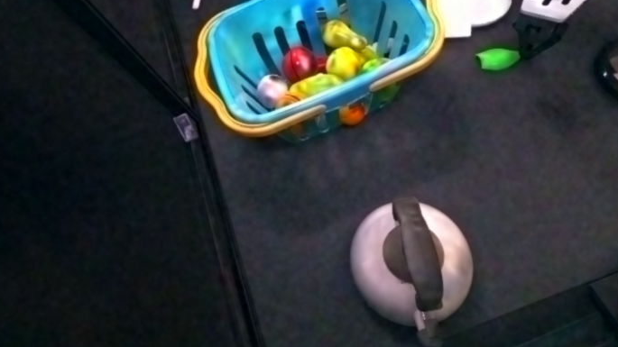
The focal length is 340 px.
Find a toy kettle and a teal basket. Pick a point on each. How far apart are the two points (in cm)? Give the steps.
Toy kettle: pixel (418, 243), depth ≈ 27.7 cm
Teal basket: pixel (233, 37), depth ≈ 44.5 cm
Offset across the image ≈ 28.7 cm
Depth offset = 44.5 − 27.7 = 16.8 cm
Total distance = √(offset across the image² + depth offset²) = √(28.7² + 16.8²) = 33.3 cm
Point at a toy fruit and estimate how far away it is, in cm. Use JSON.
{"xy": [302, 59], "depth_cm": 46.7}
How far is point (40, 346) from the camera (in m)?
0.166
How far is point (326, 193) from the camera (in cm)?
44.1
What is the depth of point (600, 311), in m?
0.337
